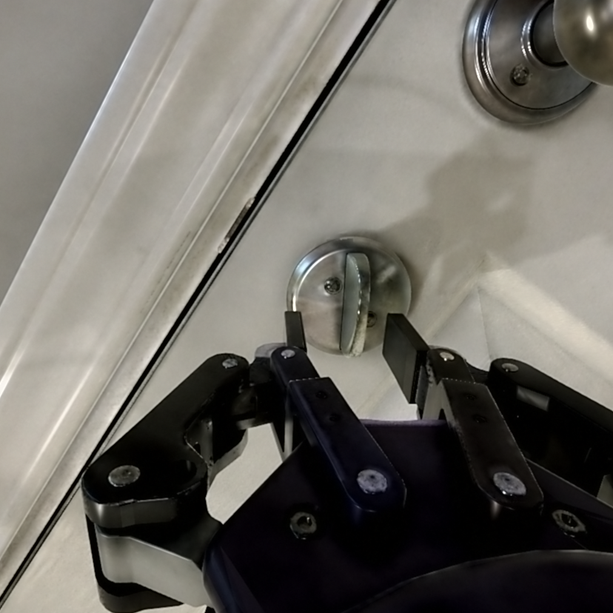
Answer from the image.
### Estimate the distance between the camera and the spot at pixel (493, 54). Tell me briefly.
The depth of the spot at pixel (493, 54) is 152 millimetres.

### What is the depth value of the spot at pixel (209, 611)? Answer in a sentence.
In camera coordinates, the spot at pixel (209, 611) has a depth of 71 millimetres.

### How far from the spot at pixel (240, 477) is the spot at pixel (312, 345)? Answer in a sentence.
The distance separating the spot at pixel (312, 345) and the spot at pixel (240, 477) is roughly 98 millimetres.

